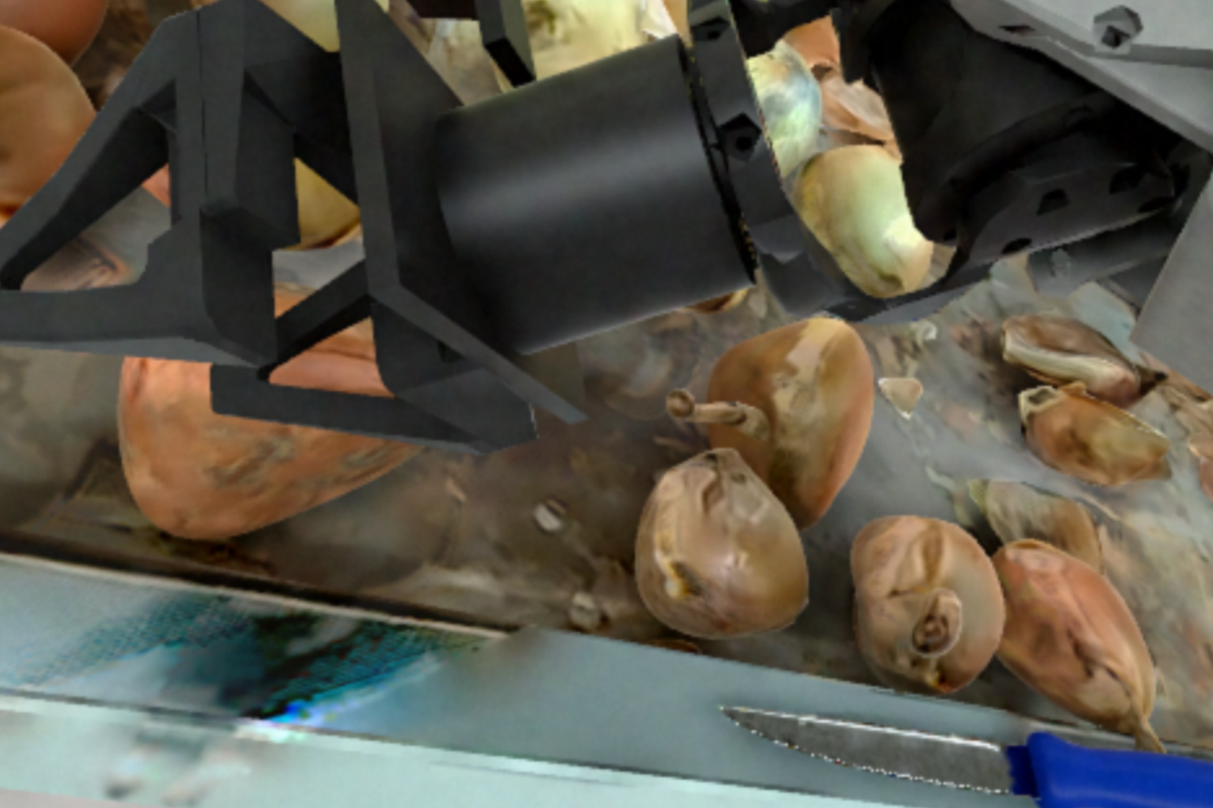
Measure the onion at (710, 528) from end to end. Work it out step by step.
Physical span ≈ 7.1 cm
Edge pixels: (693, 458), (737, 636)
Span in the image = √((737 - 693)² + (636 - 458)²) = 183 px
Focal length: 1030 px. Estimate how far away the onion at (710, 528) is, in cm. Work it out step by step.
Distance from the camera = focal length × physical span / span in the image = 1030 × 7.1 / 183 = 40.0 cm
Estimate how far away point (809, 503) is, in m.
0.445
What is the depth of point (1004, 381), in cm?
61.7
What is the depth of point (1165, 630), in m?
0.566
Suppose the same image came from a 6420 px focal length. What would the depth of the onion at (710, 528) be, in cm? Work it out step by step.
Distance from the camera = focal length × physical span / span in the image = 6420 × 7.1 / 183 = 249.1 cm
